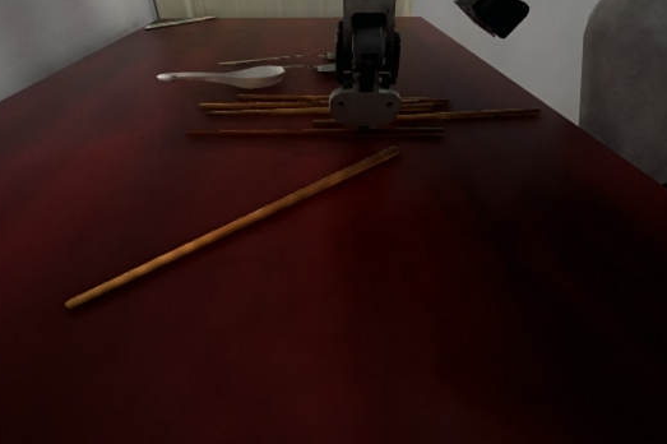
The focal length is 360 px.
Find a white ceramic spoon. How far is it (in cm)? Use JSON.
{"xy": [262, 81], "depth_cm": 43.2}
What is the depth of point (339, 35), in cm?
27.1
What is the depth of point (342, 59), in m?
0.278
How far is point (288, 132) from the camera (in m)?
0.339
